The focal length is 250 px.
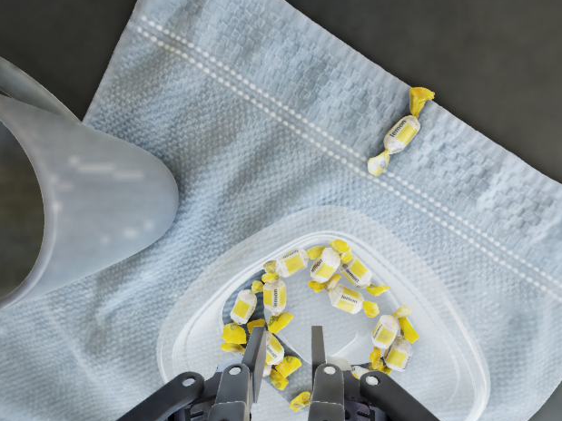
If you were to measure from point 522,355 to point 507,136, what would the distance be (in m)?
0.16

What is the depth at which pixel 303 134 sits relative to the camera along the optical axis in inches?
7.13

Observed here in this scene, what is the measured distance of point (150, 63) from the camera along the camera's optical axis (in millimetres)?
196

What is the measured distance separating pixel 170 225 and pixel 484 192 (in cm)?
22.5

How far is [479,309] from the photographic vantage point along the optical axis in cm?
16.9

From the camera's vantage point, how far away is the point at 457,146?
0.17 metres

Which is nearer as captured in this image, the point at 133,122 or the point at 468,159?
the point at 468,159

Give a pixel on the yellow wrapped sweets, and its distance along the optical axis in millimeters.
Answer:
(290, 264), 172 millimeters

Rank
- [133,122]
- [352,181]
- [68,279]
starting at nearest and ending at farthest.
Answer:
[68,279] < [352,181] < [133,122]

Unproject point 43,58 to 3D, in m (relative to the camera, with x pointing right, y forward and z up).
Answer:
(-0.175, 0.215, 0.111)

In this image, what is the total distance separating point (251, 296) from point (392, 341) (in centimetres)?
11.0

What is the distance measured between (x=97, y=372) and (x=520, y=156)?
1.197ft

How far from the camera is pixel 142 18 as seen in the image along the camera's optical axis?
0.634 ft

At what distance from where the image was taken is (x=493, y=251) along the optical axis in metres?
0.17

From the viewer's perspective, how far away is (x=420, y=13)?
0.556ft

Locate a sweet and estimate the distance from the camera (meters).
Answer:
(275, 305), 0.180 meters

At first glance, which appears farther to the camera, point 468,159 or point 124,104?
point 124,104

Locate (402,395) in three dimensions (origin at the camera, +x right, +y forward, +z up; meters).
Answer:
(0.047, 0.086, -0.071)

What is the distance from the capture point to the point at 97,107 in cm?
20.6
